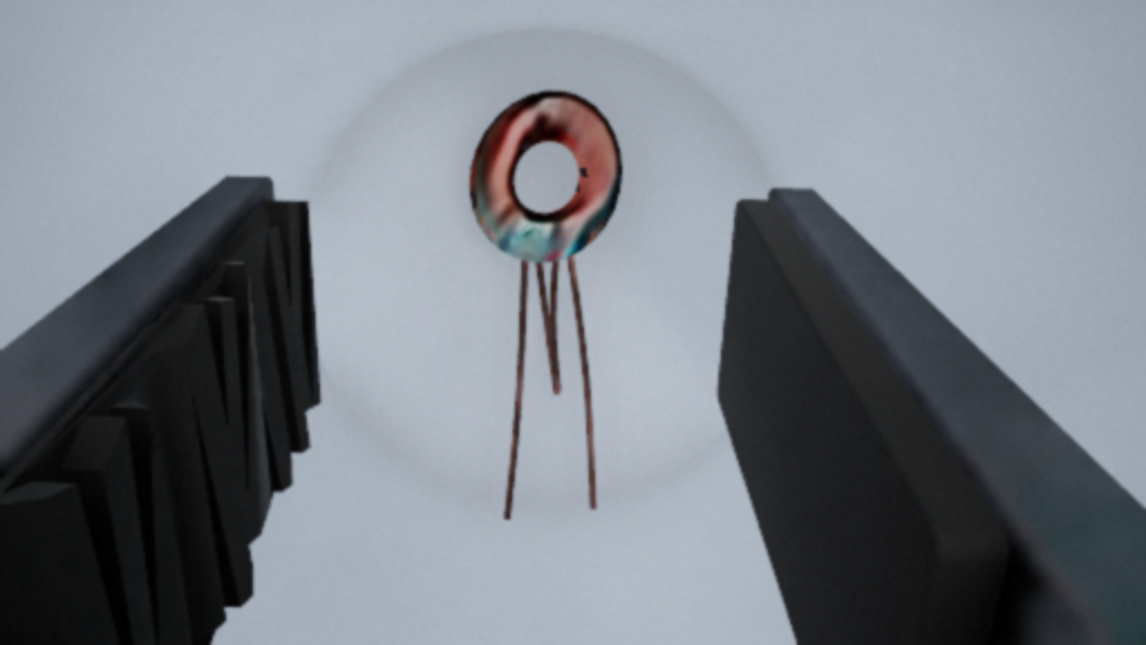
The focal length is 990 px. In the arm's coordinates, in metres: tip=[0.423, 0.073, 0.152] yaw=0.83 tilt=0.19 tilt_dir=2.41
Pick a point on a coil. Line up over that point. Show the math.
Coil: at (538, 117)
Where the gripper would land: (535, 184)
Offset right in the image ~ 0.001 m
Offset up in the image ~ 0.013 m
Image right, in the arm's axes = (cos(yaw), sin(yaw)) = (cos(0.83), sin(0.83)) = (0.675, 0.738)
Image up, in the arm's axes = (-sin(yaw), cos(yaw)) = (-0.738, 0.675)
Move = offset right * image right + offset up * image up = 0.001 * (0.675, 0.738) + 0.013 * (-0.738, 0.675) = (-0.009, 0.010) m
New position = tip + move = (0.423, 0.073) + (-0.009, 0.010) = (0.414, 0.083) m
Length of the move = sqrt((-0.009)**2 + 0.010**2) = 0.013 m
Lined up before the move (within 0.02 m)? 0.013 < 0.02, so yes
